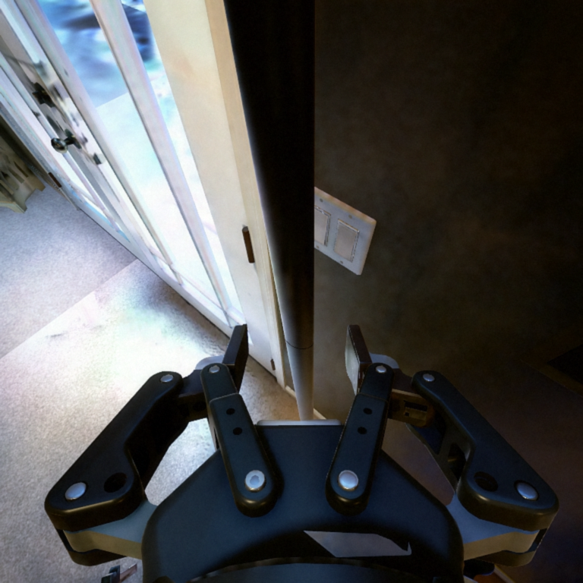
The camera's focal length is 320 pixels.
**Identify the one closer to the camera: the spot at pixel (197, 499) or the spot at pixel (349, 312).**
The spot at pixel (197, 499).

**Identify the one closer to the camera: the spot at pixel (549, 471) or the spot at pixel (250, 476).**
The spot at pixel (250, 476).

**Identify the one closer to the camera: the spot at pixel (56, 508) or the spot at pixel (282, 390).**
The spot at pixel (56, 508).

